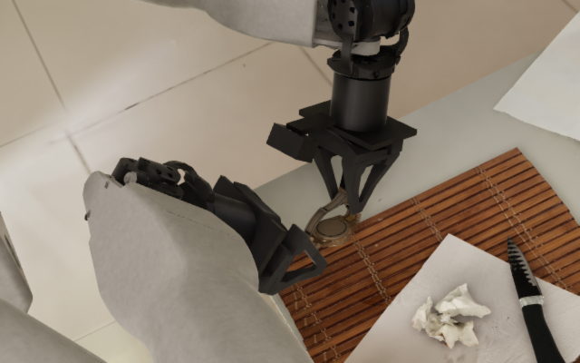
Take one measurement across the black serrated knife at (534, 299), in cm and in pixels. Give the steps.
Physical size: about 2.6 cm
Edges: (520, 304), (544, 296)
Apparent size = sqrt((544 - 520)^2 + (304 - 296)^2) = 25 px
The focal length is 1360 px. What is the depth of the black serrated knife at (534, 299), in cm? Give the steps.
Depth = focal length * physical size / apparent size = 1360 * 2.6 / 25 = 141.4 cm
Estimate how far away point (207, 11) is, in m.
1.341
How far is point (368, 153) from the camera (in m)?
1.335
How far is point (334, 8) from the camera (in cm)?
128.5
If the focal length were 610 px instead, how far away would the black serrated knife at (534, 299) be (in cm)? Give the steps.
Depth = focal length * physical size / apparent size = 610 * 2.6 / 25 = 63.4 cm
